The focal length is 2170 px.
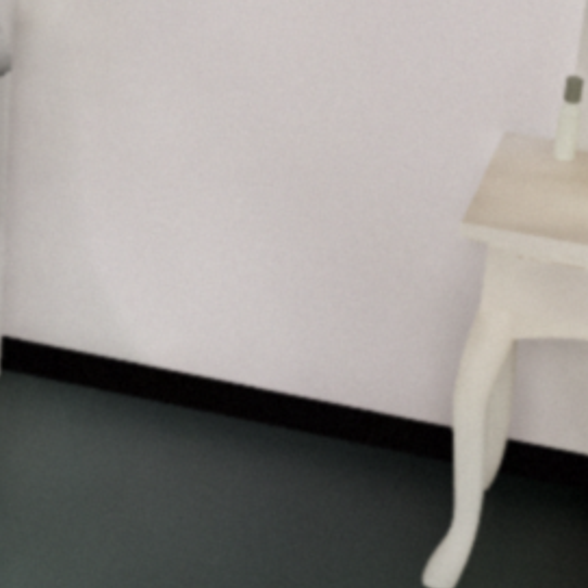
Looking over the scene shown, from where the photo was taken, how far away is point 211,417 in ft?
15.04

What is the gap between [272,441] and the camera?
14.815 ft

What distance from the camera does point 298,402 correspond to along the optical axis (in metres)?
4.54

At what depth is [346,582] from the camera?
407.1 cm

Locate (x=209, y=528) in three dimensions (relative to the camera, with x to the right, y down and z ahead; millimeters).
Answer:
(-163, 451, 4198)

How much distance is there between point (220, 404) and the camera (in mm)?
4588

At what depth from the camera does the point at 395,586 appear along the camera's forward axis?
4072 mm

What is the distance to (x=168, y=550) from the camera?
4.12 metres

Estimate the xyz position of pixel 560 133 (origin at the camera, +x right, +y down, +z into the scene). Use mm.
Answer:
(497, -299, 4030)

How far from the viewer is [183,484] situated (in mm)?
4332

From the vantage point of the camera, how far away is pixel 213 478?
4.36m

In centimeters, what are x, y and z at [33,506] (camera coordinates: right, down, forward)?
(-50.3, 41.1, 421.3)
